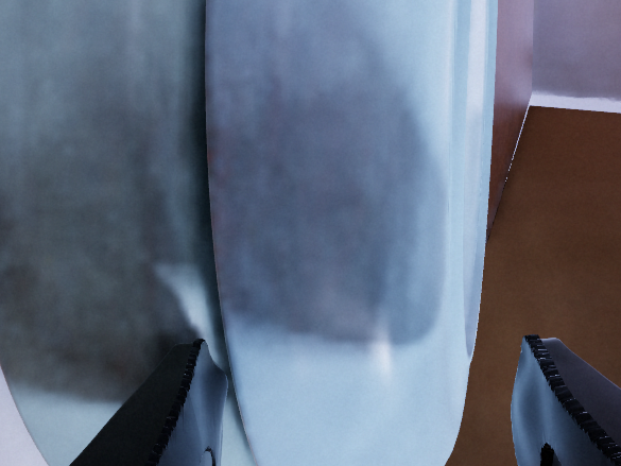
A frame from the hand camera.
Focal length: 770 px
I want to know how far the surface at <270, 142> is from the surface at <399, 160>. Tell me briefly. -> Around 1.6 centimetres, point to point.
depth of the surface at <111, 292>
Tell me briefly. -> It's 9.1 centimetres away.
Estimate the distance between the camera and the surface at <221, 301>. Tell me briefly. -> I'd estimate 9.2 centimetres.
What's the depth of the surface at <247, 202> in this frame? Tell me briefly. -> Around 8.7 centimetres.
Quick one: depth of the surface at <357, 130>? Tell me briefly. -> About 8.7 centimetres.
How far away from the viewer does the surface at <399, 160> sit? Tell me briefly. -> Its depth is about 9.0 centimetres.
